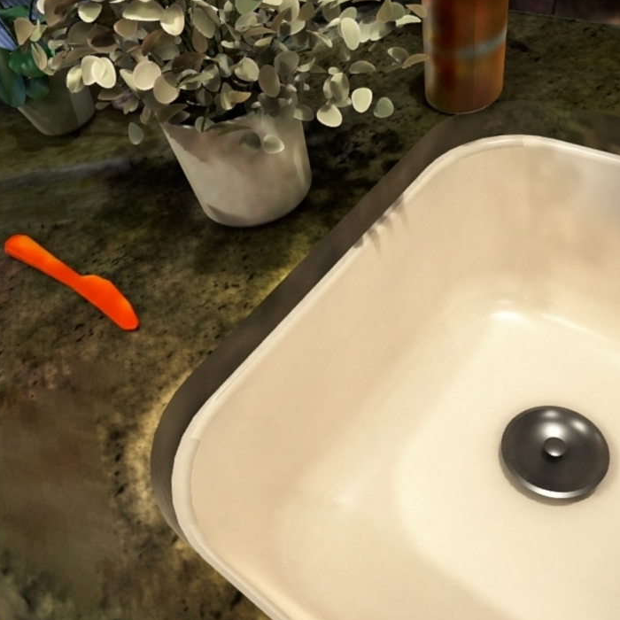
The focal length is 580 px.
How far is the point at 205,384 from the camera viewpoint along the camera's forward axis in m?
0.382

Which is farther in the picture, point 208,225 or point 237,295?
point 208,225

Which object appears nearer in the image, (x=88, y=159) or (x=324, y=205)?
(x=324, y=205)

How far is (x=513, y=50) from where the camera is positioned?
0.533 m

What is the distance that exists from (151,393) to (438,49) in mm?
331

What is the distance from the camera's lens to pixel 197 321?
0.394m

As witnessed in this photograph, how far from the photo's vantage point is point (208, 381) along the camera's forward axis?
383mm

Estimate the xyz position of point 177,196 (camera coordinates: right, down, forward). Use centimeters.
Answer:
(-11.1, -9.4, 49.3)

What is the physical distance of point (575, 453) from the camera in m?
0.495

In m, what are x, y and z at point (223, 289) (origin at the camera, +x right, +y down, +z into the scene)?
(-0.061, -0.014, 0.410)

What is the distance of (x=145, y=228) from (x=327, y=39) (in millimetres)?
219

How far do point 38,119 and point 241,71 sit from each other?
12.92 inches

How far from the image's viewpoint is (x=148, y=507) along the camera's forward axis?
311mm

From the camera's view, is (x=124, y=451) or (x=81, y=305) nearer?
(x=124, y=451)

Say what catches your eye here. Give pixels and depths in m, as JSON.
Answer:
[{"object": "sink strainer", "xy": [546, 442], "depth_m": 0.491}, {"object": "soap bottle", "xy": [477, 45], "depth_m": 0.441}, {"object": "bushy potted plant", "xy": [245, 177], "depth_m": 0.407}]

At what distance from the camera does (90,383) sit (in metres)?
0.378

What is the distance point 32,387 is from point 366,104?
28.1cm

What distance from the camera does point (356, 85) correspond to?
0.548 m
